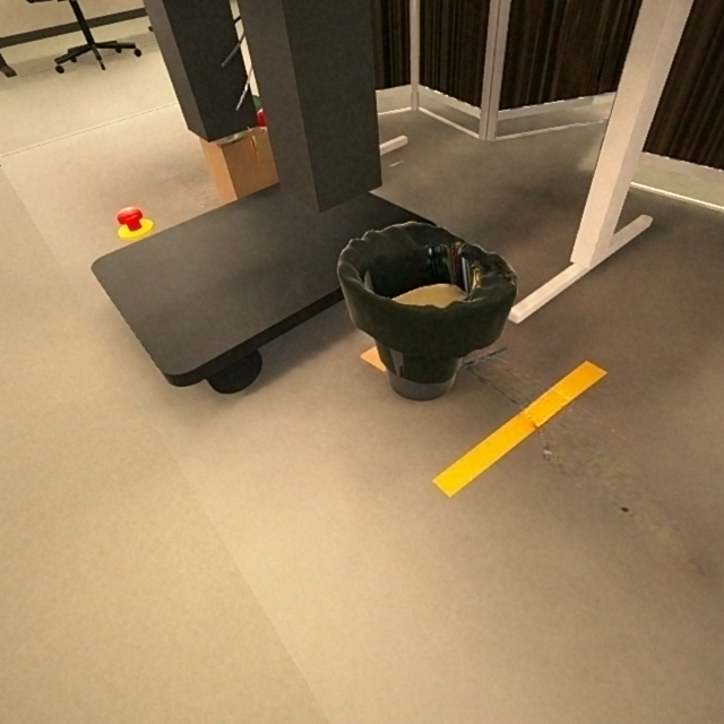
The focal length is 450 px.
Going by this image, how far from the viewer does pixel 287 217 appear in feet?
3.91

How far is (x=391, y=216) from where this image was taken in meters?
1.14

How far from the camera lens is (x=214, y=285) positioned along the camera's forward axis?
1.00 m

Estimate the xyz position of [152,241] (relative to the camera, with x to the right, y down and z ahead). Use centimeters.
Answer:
(-55.2, -31.7, 117.3)

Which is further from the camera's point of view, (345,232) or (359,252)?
(345,232)

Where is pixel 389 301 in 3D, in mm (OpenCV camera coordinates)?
(42, -91, 671)

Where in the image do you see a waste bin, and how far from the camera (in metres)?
[397,281], 0.824 metres

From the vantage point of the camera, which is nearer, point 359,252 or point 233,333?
point 359,252

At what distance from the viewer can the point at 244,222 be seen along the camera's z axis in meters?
1.20

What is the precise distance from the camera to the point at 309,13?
59.6 cm

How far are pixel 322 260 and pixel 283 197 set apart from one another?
1.204 ft

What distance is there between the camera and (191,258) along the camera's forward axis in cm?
109.5

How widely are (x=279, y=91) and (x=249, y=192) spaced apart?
710 millimetres

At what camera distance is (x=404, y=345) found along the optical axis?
0.72 m

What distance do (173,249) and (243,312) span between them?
0.36 meters

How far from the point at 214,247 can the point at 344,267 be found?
20.56 inches

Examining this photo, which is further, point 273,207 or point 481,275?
point 273,207

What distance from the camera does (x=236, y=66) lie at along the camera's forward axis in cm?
102.5
